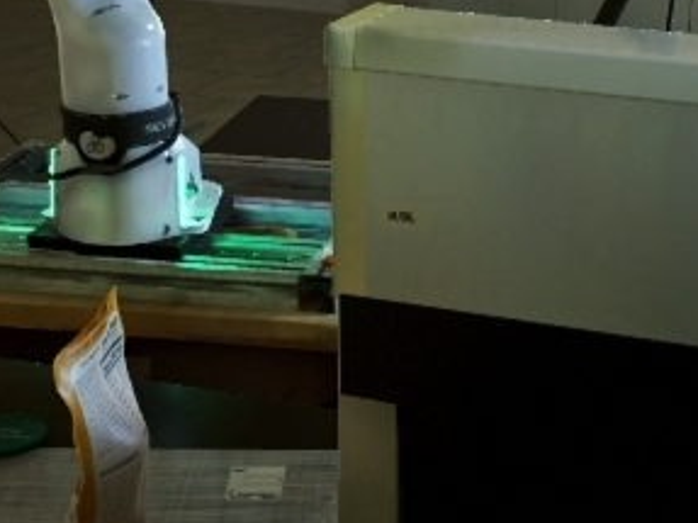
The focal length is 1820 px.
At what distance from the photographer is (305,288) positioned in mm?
1909

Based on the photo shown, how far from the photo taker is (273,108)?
282.9 cm

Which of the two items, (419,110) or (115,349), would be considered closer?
(419,110)

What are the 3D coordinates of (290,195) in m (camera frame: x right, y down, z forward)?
(-0.072, -0.081, 2.276)

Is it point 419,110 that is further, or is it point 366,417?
point 366,417

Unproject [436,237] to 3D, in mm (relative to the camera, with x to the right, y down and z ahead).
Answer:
(55, -15, 1140)

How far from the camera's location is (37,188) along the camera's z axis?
220.3 centimetres

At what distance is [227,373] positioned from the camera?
1.941m

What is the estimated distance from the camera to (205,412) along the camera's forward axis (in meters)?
1.648

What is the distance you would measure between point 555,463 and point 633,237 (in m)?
0.163

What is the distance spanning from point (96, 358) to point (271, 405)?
36.2 cm

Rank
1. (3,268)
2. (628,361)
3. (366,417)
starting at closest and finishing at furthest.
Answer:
(628,361) → (366,417) → (3,268)

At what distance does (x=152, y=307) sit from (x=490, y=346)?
84.3 cm

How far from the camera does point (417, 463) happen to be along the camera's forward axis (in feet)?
3.921

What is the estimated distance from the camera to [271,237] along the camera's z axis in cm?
202.2

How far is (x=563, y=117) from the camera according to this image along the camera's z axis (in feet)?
3.544

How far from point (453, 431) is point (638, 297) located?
161 mm

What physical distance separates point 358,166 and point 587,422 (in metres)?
0.215

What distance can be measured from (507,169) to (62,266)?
3.116 feet

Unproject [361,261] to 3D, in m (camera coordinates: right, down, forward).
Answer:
(0.008, 0.000, 1.168)

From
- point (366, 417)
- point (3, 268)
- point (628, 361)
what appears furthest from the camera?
point (3, 268)

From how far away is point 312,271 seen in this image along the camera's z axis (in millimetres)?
1919

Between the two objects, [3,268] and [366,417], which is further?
[3,268]
